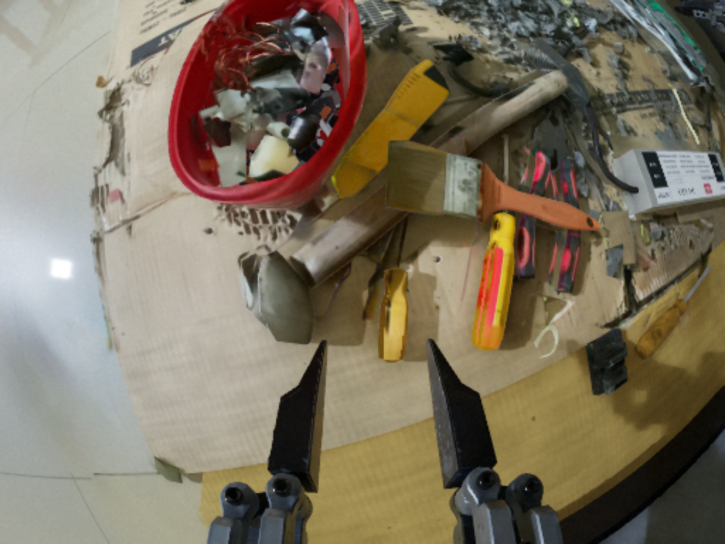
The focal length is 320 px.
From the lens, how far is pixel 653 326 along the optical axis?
0.759 feet

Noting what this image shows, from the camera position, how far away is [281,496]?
0.221 ft

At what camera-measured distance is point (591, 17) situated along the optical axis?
0.27 metres

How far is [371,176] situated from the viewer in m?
0.24

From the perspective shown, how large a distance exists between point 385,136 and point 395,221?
0.242 ft

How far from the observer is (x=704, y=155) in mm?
232

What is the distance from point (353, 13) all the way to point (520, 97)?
0.525ft

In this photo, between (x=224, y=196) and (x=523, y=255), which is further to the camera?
(x=523, y=255)

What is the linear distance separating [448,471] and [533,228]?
0.21m

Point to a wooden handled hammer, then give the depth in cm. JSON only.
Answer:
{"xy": [476, 125], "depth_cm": 23.3}

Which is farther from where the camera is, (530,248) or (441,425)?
(530,248)

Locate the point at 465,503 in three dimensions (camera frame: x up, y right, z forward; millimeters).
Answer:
(-65, 29, 72)

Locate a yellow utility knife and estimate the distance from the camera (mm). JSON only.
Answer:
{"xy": [415, 105], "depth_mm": 248}

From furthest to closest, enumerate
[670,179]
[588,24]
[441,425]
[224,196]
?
1. [588,24]
2. [670,179]
3. [224,196]
4. [441,425]

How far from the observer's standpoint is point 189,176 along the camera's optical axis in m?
0.17

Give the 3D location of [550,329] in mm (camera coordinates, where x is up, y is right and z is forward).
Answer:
(-48, 157, 238)

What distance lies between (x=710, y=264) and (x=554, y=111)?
293 mm

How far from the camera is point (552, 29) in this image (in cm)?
26.1

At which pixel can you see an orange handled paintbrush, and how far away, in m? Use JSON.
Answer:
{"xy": [409, 184], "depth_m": 0.217}

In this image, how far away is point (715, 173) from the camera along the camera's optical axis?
0.23 meters
